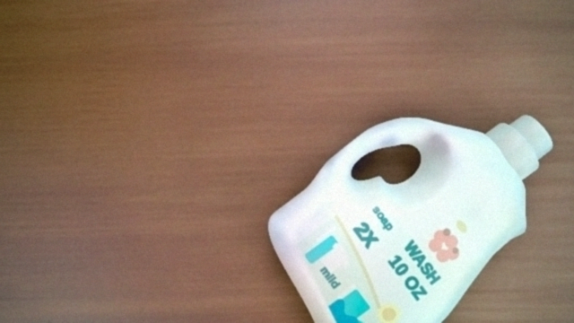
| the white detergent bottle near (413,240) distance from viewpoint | 181mm |
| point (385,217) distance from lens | 181mm |
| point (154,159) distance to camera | 213mm |
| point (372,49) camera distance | 209mm |
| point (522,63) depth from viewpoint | 208mm |
